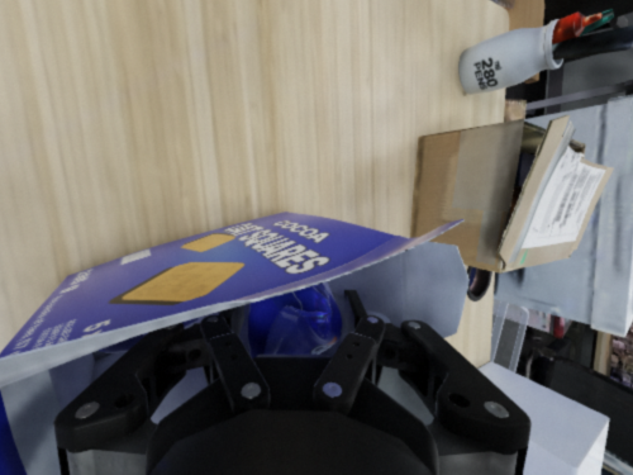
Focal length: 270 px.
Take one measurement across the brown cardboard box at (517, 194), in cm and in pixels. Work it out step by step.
Physical span ≈ 27.7 cm
Endpoints: (411, 213), (608, 179)
Apparent span = sqrt((608 - 411)^2 + (213 - 179)^2) = 200 px
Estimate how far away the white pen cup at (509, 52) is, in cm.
33.6
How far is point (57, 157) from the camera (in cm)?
17.5
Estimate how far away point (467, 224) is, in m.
0.311
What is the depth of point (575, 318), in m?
0.626
